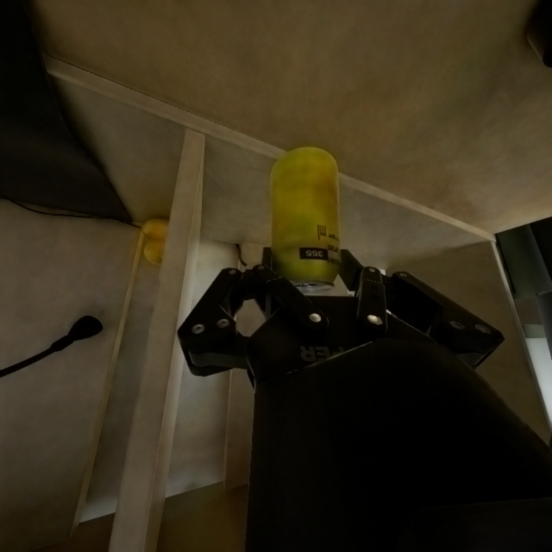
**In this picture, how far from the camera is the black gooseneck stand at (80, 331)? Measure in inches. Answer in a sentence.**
The black gooseneck stand at (80, 331) sits 9.4 inches from the camera.

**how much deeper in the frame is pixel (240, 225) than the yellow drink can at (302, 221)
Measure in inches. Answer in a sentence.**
Pixel (240, 225) sits deeper in the scene than the yellow drink can at (302, 221), by 8.2 inches.

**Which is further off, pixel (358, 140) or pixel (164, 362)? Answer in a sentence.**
Of the two, pixel (358, 140) and pixel (164, 362), the farther is pixel (358, 140).

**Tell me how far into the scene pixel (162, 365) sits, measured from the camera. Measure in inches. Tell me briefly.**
The picture puts pixel (162, 365) at a depth of 5.0 inches.

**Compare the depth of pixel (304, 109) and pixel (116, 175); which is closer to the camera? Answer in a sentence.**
Between pixel (304, 109) and pixel (116, 175), the one more in the foreground is pixel (304, 109).

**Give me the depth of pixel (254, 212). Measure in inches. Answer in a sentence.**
Judging by eye, pixel (254, 212) is 12.1 inches from the camera.

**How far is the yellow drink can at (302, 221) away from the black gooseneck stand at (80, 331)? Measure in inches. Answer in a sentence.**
The straight-line distance between the yellow drink can at (302, 221) and the black gooseneck stand at (80, 331) is 12.5 inches.

